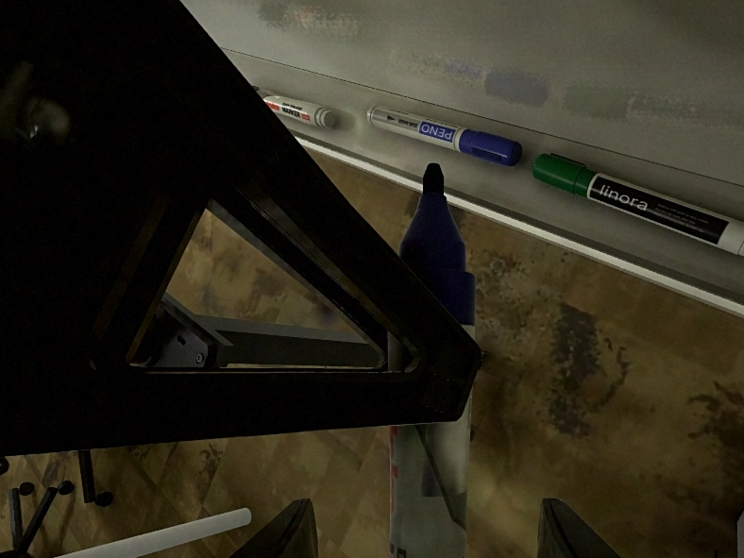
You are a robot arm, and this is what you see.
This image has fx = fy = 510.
Q: To center the gripper on the white marker seen at (303, 109), go left or right?
A: left
Q: Do we move right or left to line up with point (712, 224)?
A: right
Q: Between point (386, 258) and point (304, 109), which sits closer to the tool tip?
A: point (386, 258)
Q: how far forward must the claw go to be level with the white marker seen at (303, 109)
Answer in metres. Number only.
A: 0.394
Q: How much further along its pointing direction must the tool tip go to reach the level of point (712, 224) (metres)? Number only.
A: 0.192
